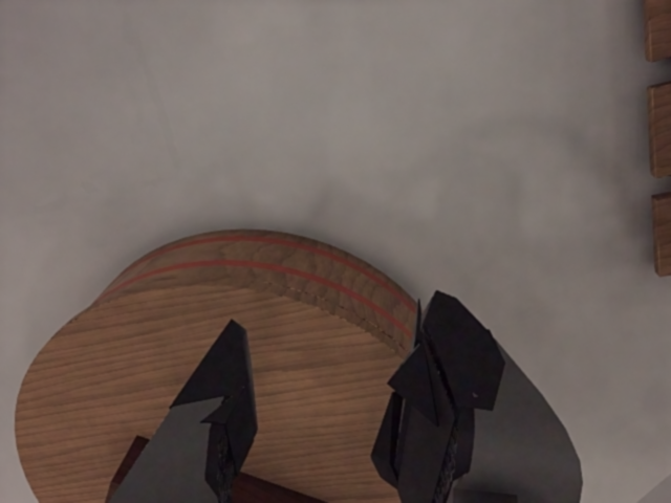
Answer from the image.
For this frame, decide whether the end effector is aligned with the tub at <360, 280> to within 2 centimeters.
Nope
Left or right of the claw is the surface at <639, 44>?
right
gap between jaw tips and the surface at <301, 228> (cm)?
9.0
What's the z-distance of the tub at <360, 280> from the camera (cm)?
20.8
Would moving the gripper 16 centimeters in its pointing direction leave it still before the surface at <542, 245>?
Nope
Relative to where the hand is now, is the surface at <542, 245> left or right?
right
